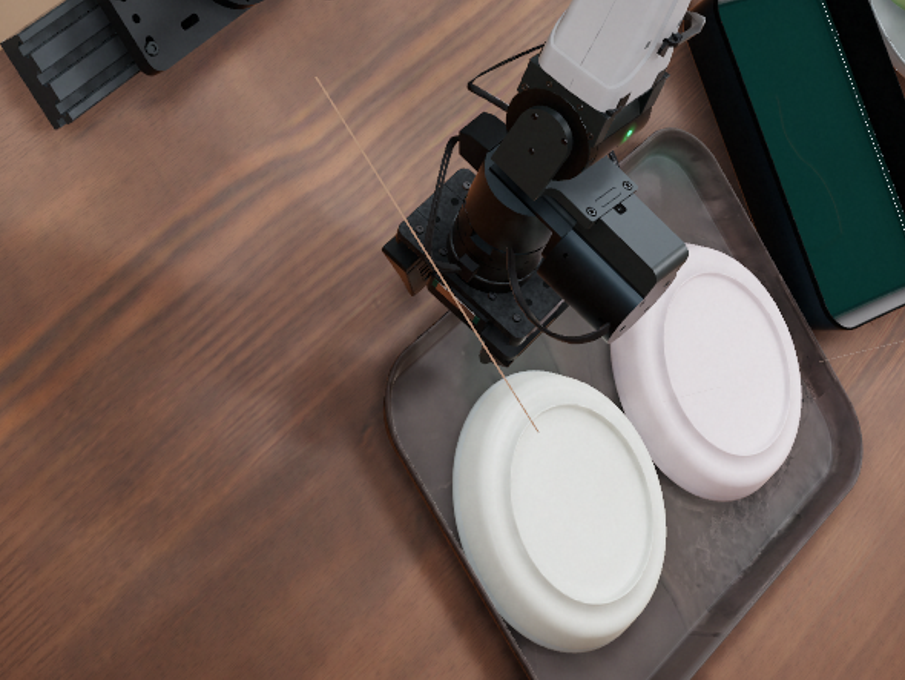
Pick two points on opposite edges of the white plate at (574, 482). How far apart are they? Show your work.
Physical size: about 17.9 cm
Edges: (496, 382), (621, 632)
Apparent size = sqrt((621 - 496)^2 + (632 - 382)^2) = 280 px
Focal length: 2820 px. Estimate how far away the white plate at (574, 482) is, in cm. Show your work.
Depth = focal length * physical size / apparent size = 2820 * 17.9 / 280 = 180.3 cm
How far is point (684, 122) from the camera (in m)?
2.050
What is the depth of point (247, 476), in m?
1.673
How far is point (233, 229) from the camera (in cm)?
172.2
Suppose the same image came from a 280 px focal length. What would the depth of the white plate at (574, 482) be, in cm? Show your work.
Depth = focal length * physical size / apparent size = 280 * 17.9 / 280 = 17.9 cm
